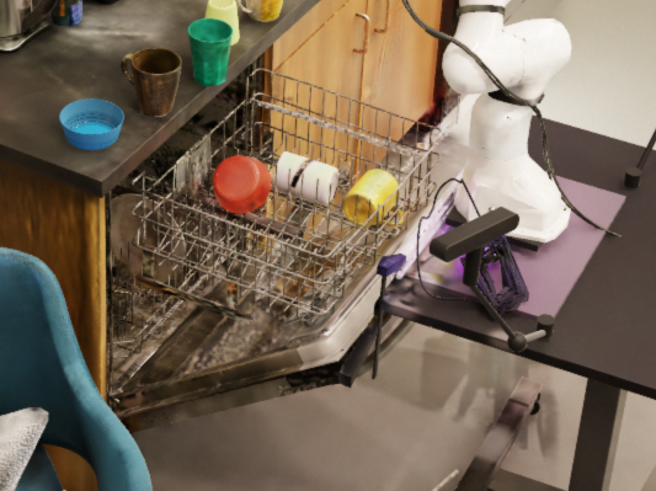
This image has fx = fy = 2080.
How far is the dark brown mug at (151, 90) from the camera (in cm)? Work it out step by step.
True size ~ 13.1 cm
Edges: (151, 47), (151, 115)
Size in pixels = 115 - 47 = 68 px
Depth = focal length * true size / size in pixels = 2080 * 13.1 / 68 = 400.7 cm
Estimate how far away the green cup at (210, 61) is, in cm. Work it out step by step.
True size ~ 13.4 cm
Edges: (210, 18), (210, 86)
Size in pixels = 86 - 18 = 68 px
Depth = focal length * true size / size in pixels = 2080 * 13.4 / 68 = 409.9 cm
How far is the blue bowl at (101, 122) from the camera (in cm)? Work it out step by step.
True size ~ 11.3 cm
Edges: (61, 124), (121, 124)
Size in pixels = 121 - 61 = 60 px
Depth = focal length * true size / size in pixels = 2080 * 11.3 / 60 = 391.7 cm
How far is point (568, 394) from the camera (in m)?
4.764
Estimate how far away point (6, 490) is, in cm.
369.7
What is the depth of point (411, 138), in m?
5.546
